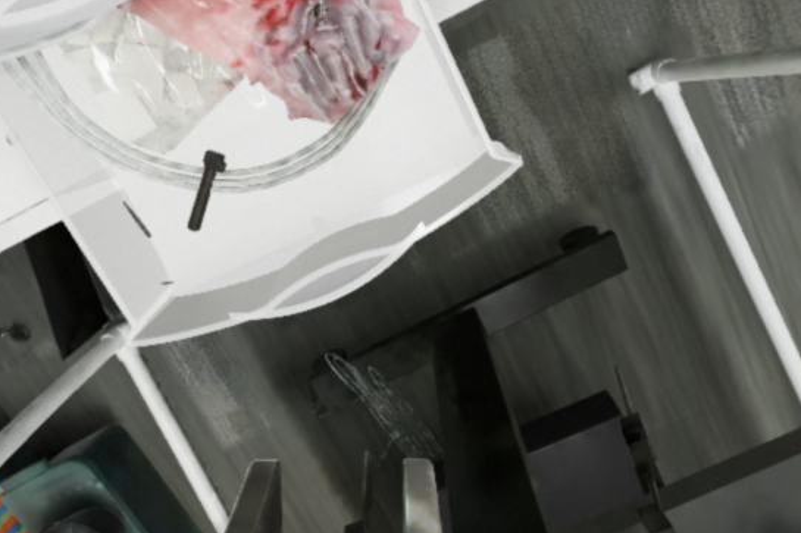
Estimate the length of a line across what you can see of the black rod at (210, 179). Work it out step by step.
Physical span ≈ 3.5 cm
Endpoints: (198, 230), (217, 151)
Apparent span = sqrt((217 - 198)^2 + (230 - 151)^2) = 81 px
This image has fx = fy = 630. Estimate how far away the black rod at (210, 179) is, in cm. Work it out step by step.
Distance from the camera = focal length * physical span / apparent span = 630 * 3.5 / 81 = 27.2 cm
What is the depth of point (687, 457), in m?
1.305
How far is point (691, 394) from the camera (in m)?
1.272
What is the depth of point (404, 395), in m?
1.284
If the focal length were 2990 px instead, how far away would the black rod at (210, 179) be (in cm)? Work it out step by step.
Distance from the camera = focal length * physical span / apparent span = 2990 * 3.5 / 81 = 129.2 cm
